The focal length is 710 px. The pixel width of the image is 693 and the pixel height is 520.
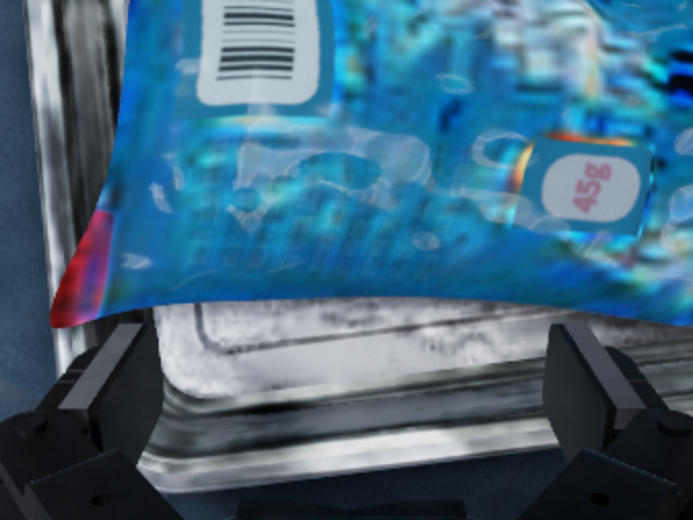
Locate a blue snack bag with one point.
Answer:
[475, 128]

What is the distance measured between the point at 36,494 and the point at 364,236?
0.374 ft

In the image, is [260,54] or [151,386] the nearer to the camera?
[151,386]

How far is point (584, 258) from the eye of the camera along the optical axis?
18.7 centimetres

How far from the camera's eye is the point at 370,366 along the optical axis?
21.3cm

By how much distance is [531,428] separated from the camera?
19.4cm

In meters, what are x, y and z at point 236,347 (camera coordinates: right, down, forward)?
(-0.033, 0.027, 0.214)

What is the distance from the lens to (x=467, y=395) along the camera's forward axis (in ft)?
0.678

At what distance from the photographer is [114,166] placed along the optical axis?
199 millimetres

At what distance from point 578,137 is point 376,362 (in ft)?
0.282

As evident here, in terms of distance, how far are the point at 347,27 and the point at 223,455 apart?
120 millimetres

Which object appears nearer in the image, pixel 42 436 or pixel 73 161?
pixel 42 436

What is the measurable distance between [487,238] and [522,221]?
0.010 m

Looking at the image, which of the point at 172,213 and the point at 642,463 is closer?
the point at 642,463

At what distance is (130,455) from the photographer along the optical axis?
0.135 metres

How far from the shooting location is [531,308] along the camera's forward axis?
0.698 feet

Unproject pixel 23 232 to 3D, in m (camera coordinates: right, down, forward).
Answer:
(-0.100, -0.009, 0.222)

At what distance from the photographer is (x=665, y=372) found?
0.205 m
